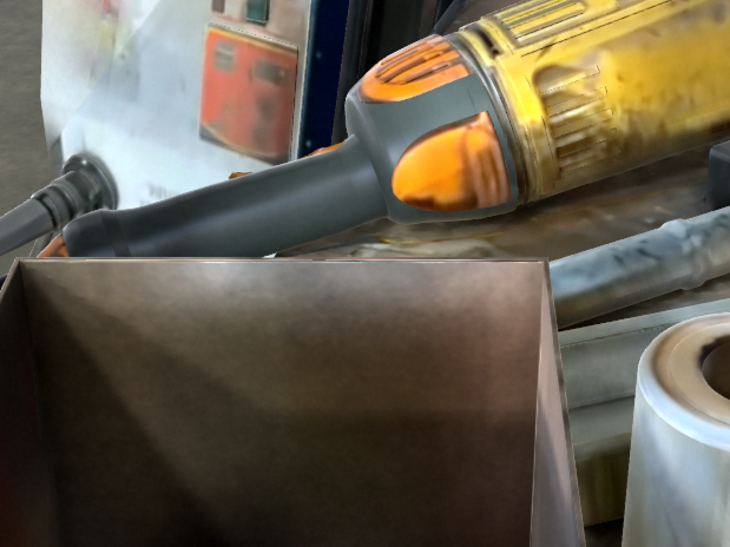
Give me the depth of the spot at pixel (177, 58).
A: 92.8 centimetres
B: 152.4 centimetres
B: 152.4 centimetres
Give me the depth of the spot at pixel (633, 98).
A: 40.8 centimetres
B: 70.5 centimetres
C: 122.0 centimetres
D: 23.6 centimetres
B: 70.5 centimetres
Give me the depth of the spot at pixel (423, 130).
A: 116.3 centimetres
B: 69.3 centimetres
B: 69.3 centimetres
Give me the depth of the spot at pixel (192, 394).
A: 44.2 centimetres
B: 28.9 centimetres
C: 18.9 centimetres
A: 44.2 centimetres
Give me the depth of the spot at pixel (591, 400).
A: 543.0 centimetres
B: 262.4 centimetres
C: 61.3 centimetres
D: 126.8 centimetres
C: 61.3 centimetres
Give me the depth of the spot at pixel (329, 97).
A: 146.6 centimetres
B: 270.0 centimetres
A: 146.6 centimetres
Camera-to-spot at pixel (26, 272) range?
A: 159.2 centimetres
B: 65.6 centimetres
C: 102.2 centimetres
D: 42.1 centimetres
D: 42.1 centimetres
